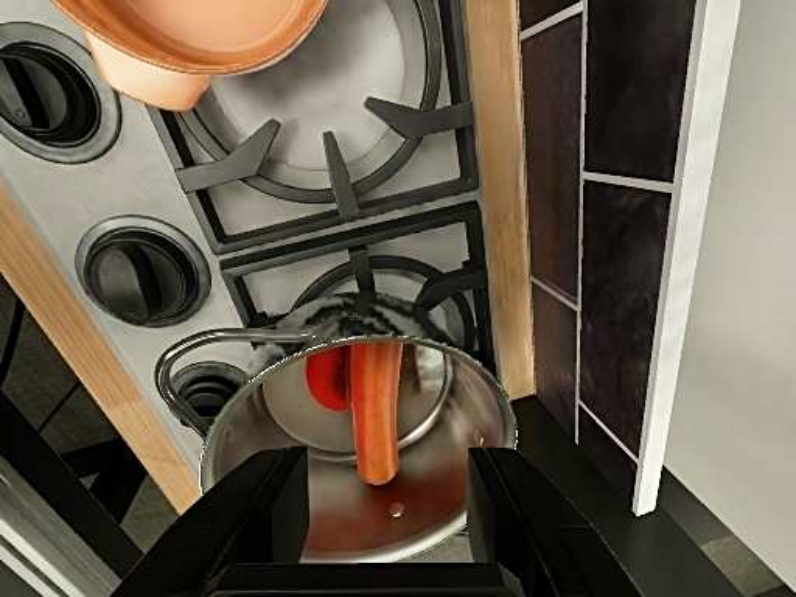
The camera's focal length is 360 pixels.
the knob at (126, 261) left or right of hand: Left
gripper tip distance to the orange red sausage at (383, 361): 73 mm
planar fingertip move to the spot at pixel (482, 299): Right 52 mm, then up 40 mm
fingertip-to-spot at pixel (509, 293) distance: 170 mm
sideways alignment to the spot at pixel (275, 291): Left 63 mm
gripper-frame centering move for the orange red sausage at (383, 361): Left 4 mm, then up 17 mm
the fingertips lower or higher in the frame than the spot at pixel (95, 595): Higher
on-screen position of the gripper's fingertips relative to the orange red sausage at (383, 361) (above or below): Below
